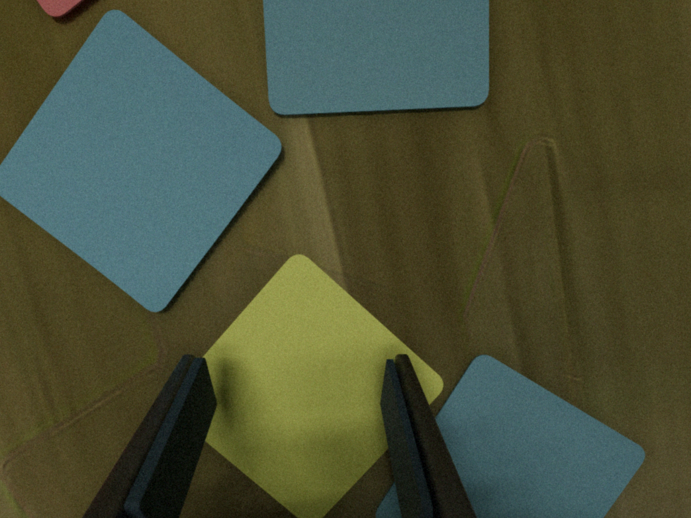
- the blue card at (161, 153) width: 0.076 meters
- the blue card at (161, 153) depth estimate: 0.115 meters
